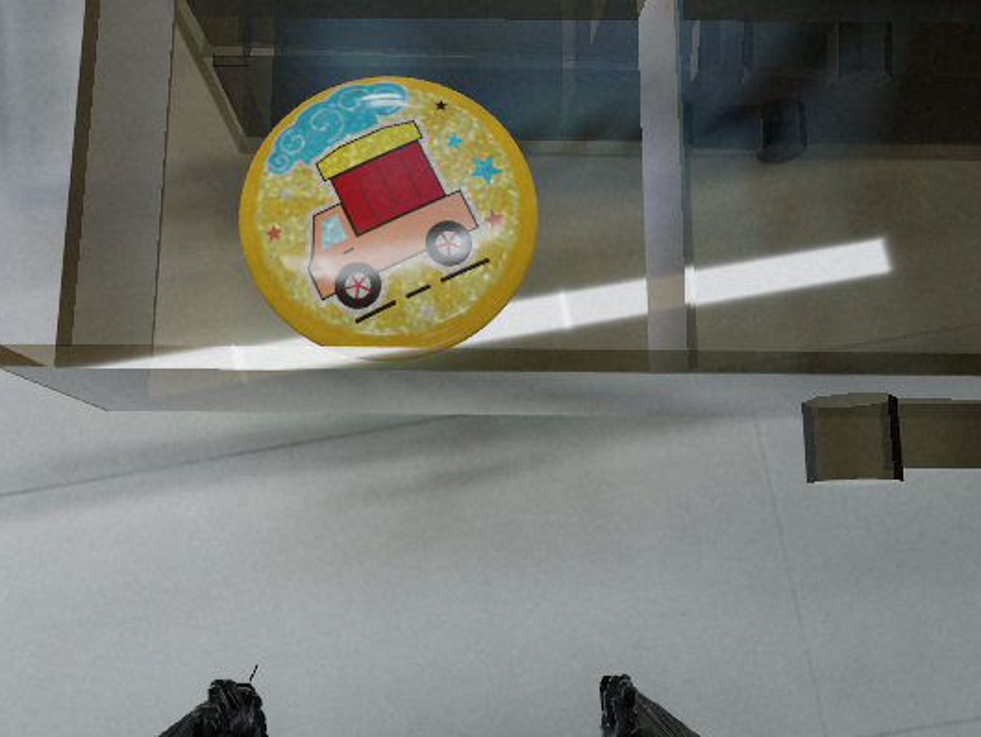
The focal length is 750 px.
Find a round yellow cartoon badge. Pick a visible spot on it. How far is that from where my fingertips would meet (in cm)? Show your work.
Where the fingertips would meet: pixel (429, 721), depth ≈ 10.2 cm
Round yellow cartoon badge: pixel (406, 178), depth ≈ 10.4 cm
Forward = object depth - fingertip depth = 10.4 - 10.2 = 0.2 cm
Right of the fingertips ≈ -0.3 cm
Down from the fingertips ≈ -7.4 cm
Straight-line distance = √(forward² + right² + down²) = √(0.2² + (-0.3)² + (-7.4)²) = 7.4 cm
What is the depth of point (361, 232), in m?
0.10
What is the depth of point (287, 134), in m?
0.11
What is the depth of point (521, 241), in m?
0.11
